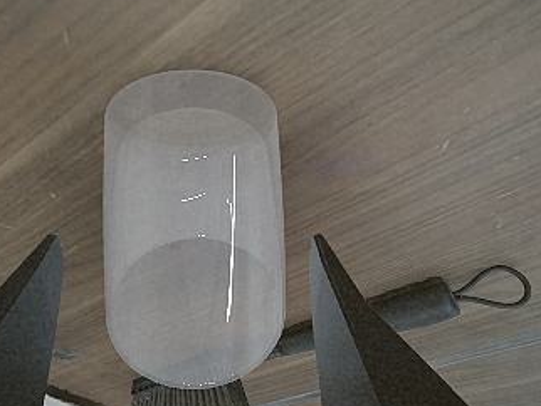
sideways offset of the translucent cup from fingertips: Right by 0.4 inches
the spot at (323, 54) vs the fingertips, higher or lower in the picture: Higher
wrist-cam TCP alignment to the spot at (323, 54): Right by 1.9 inches / up by 1.8 inches
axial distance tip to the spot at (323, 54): 2.3 inches
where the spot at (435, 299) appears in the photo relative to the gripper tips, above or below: Below
